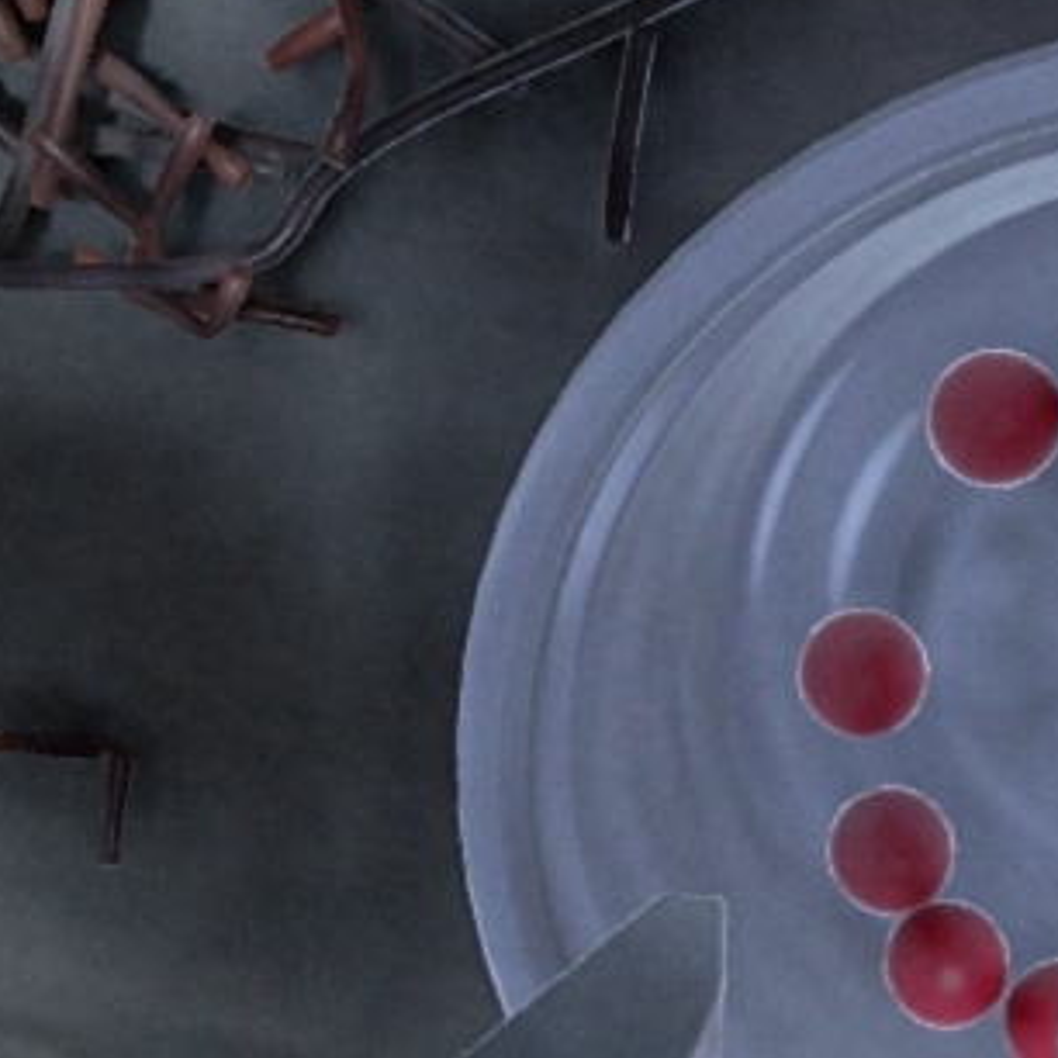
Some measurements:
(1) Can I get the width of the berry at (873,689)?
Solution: 12 millimetres
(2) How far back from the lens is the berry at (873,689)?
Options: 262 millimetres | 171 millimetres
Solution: 171 millimetres
